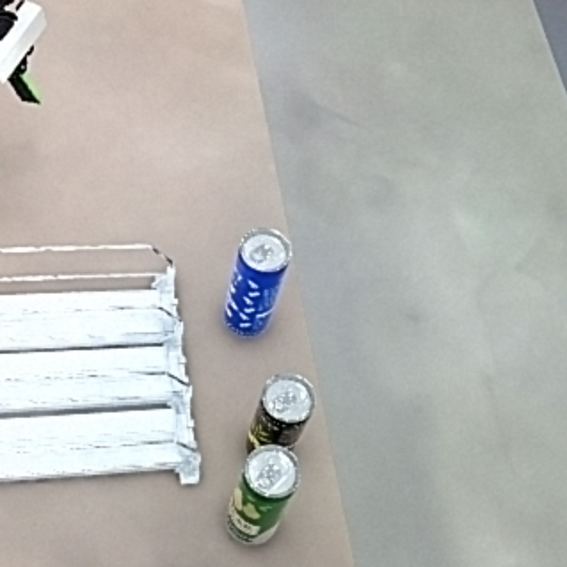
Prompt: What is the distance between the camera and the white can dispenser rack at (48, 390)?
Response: It's roughly 41.1 in from the lens.

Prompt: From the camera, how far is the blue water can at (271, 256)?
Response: Somewhere near 41.0 in.

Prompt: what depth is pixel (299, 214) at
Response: 95.5 in or so.

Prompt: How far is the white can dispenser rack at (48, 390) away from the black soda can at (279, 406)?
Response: Approximately 9.9 in.

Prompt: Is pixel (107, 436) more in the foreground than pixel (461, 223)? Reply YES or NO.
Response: YES

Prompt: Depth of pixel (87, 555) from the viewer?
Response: 37.8 in, roughly.

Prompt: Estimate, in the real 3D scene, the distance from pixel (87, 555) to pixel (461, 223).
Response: 67.3 in

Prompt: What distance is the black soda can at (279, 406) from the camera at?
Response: Estimated at 38.1 in.

